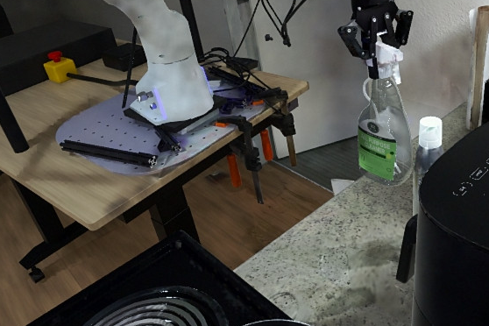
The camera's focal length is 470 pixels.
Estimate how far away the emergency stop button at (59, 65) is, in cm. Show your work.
Physical size ≈ 9.5 cm
Edges: (46, 72), (73, 60)
Apparent size = √((73 − 46)² + (72 − 60)²) = 30 px
Depth = focal length × physical size / apparent size = 470 × 9.5 / 30 = 148.8 cm
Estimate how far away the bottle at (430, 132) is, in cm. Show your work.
Physical size ≈ 5.0 cm
Edges: (430, 116), (430, 147)
Apparent size = 147 − 116 = 31 px
Depth = focal length × physical size / apparent size = 470 × 5.0 / 31 = 75.8 cm
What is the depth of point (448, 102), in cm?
136.3
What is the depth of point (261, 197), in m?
1.206
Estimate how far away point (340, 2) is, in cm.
233.5
